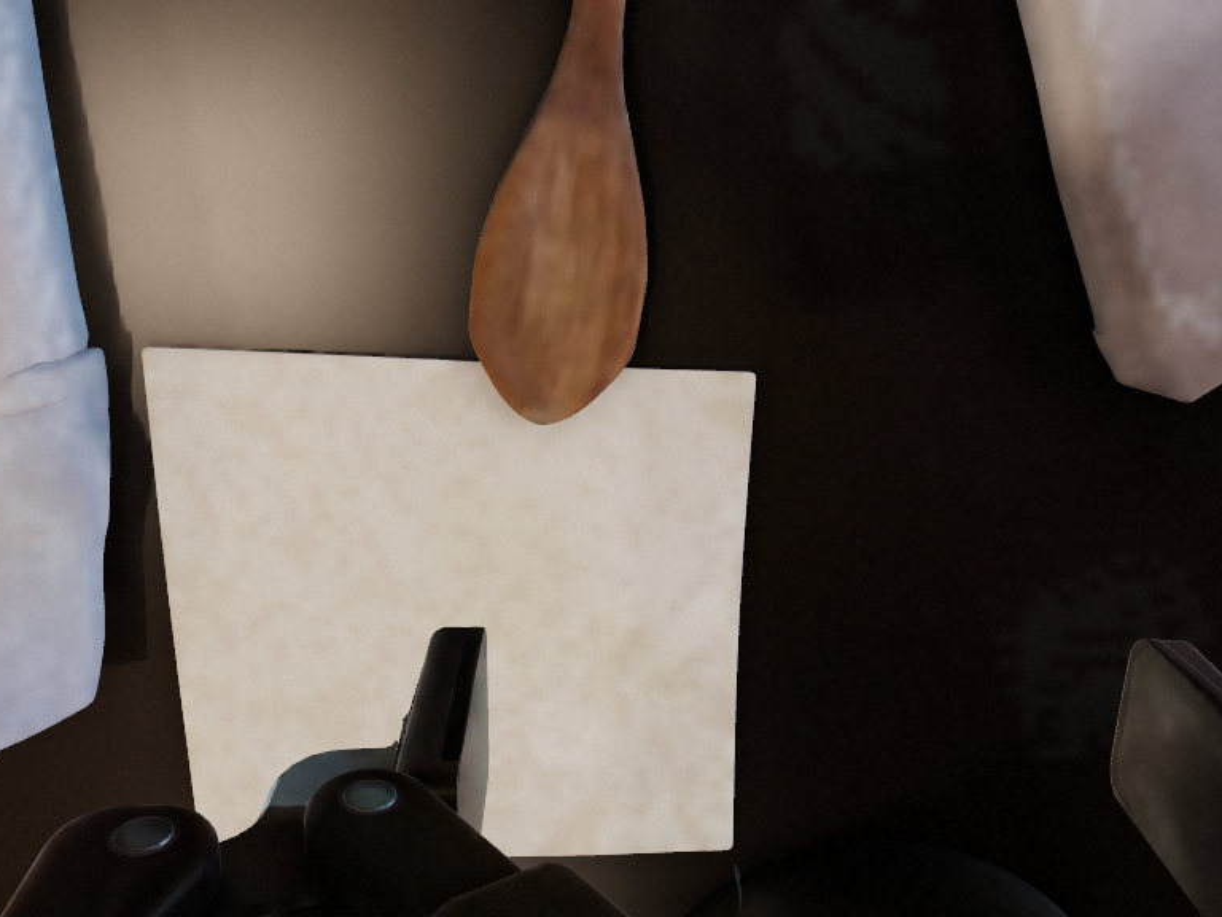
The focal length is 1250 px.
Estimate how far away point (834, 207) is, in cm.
33.4
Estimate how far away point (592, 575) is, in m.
0.36
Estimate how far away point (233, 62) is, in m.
0.32
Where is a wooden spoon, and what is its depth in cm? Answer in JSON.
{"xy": [559, 290], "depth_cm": 33.7}
